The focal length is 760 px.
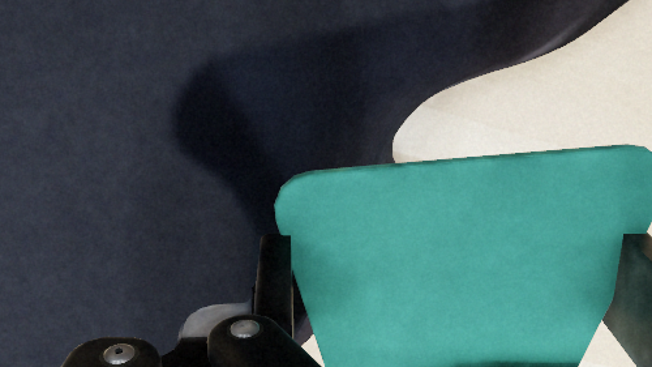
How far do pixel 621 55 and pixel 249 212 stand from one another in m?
0.18

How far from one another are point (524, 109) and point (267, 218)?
0.16 metres

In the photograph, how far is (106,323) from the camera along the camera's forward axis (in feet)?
0.73

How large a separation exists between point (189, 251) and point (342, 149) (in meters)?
0.06

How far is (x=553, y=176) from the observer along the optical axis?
0.493 ft

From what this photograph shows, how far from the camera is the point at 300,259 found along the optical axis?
0.513 ft

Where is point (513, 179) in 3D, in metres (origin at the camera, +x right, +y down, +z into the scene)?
(0.037, -0.001, 0.151)

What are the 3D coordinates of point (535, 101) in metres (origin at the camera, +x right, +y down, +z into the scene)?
(0.090, -0.035, 0.330)

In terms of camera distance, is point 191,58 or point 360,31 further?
point 360,31

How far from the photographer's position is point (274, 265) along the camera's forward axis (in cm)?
14.1

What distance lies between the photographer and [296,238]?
0.508 feet

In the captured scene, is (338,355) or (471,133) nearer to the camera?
(338,355)

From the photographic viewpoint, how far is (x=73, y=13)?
0.20 meters

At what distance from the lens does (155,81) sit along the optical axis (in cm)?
20.4

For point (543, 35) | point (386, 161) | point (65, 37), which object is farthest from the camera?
point (386, 161)

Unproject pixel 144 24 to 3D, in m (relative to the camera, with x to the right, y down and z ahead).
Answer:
(-0.048, -0.042, 0.199)

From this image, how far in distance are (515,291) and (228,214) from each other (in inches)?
3.53

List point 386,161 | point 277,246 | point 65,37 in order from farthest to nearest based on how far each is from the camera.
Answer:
point 386,161 → point 65,37 → point 277,246

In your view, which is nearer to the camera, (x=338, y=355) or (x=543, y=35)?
(x=338, y=355)

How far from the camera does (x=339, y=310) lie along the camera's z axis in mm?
160

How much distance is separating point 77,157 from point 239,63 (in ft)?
0.17

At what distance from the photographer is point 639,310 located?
0.15 m
